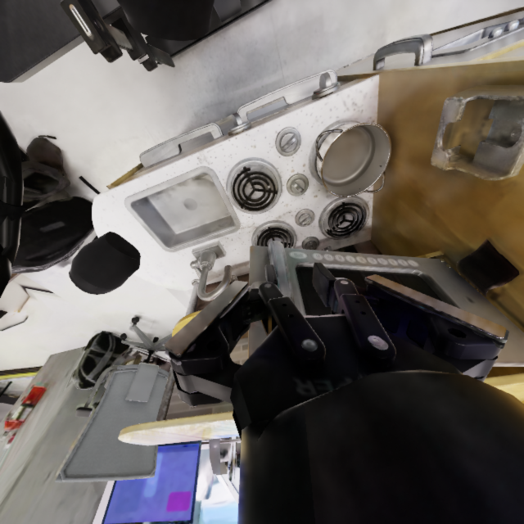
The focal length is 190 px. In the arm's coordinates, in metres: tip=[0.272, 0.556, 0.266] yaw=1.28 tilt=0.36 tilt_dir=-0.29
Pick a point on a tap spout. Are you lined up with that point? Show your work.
Tap spout: at (226, 279)
Going straight down, the gripper lands at: (268, 160)
Error right in the picture: about -0.106 m
Error up in the picture: about -0.207 m
Picture right, in the arm's axes = (cos(yaw), sin(yaw)) = (cos(1.28), sin(1.28)) = (0.287, 0.958)
Picture up, in the arm's axes = (-sin(yaw), cos(yaw)) = (-0.958, 0.287)
Move = error right * picture right + error up * picture up = -0.106 * (0.287, 0.958) + (-0.207) * (-0.958, 0.287) = (0.168, -0.161) m
New position = tip + move = (0.272, 0.556) + (0.168, -0.161) = (0.440, 0.395) m
Length of the move = sqrt(0.168^2 + (-0.161)^2) = 0.233 m
Lined up (within 0.02 m)? 0.233 >= 0.02, so no
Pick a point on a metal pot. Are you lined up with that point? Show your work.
Metal pot: at (368, 150)
Going straight down, the gripper lands at: (268, 160)
Error right in the picture: about 0.209 m
Error up in the picture: about 0.020 m
Picture right, in the arm's axes = (cos(yaw), sin(yaw)) = (cos(1.28), sin(1.28)) = (0.287, 0.958)
Picture up, in the arm's axes = (-sin(yaw), cos(yaw)) = (-0.958, 0.287)
Move = error right * picture right + error up * picture up = 0.209 * (0.287, 0.958) + 0.020 * (-0.958, 0.287) = (0.041, 0.206) m
New position = tip + move = (0.272, 0.556) + (0.041, 0.206) = (0.313, 0.762) m
Length of the move = sqrt(0.041^2 + 0.206^2) = 0.210 m
Lined up (within 0.02 m)? 0.210 >= 0.02, so no
